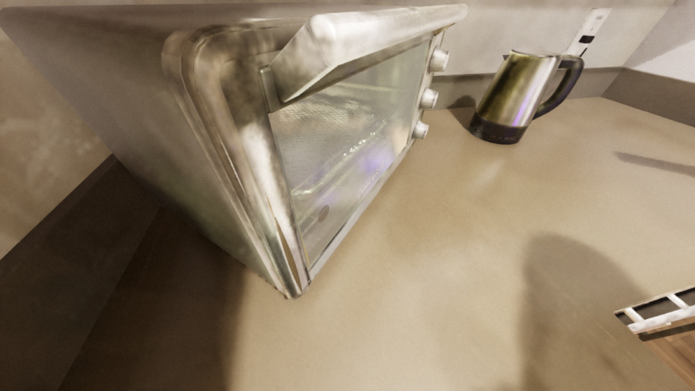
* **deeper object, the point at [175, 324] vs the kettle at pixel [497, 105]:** kettle at pixel [497, 105]
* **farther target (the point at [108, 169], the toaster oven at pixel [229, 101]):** point at [108, 169]
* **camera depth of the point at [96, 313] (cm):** 24.8
